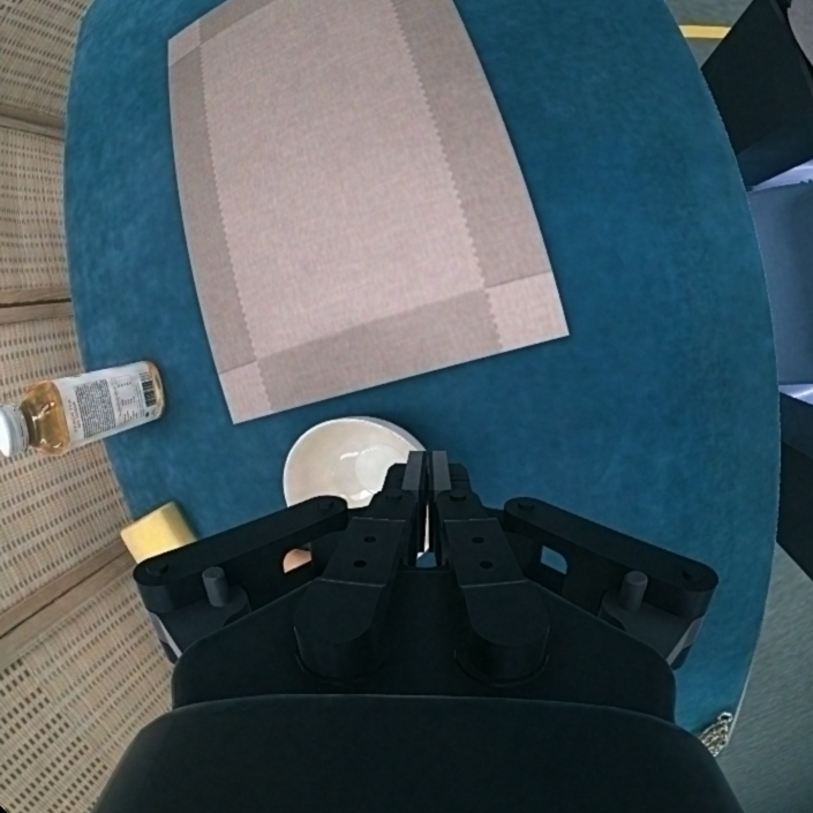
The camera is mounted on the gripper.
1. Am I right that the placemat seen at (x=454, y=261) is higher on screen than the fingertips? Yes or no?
yes
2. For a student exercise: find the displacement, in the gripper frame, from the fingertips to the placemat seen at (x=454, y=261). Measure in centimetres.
right by 1.8 cm, up by 9.4 cm, forward by 16.7 cm
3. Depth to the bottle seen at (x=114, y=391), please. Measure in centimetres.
30.2 cm
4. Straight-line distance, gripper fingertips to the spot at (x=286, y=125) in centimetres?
32.1 cm
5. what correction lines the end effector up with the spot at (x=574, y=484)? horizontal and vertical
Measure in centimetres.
right by 11.3 cm, down by 7.4 cm
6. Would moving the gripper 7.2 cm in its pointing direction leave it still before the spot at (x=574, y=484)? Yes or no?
yes
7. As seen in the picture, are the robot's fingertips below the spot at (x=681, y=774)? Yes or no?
no
